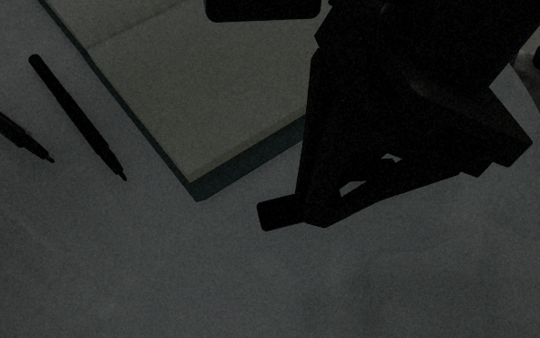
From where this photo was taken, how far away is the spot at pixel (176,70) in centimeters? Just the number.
42.1

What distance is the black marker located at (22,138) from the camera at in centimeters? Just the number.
39.0

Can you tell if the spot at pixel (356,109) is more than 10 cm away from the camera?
yes

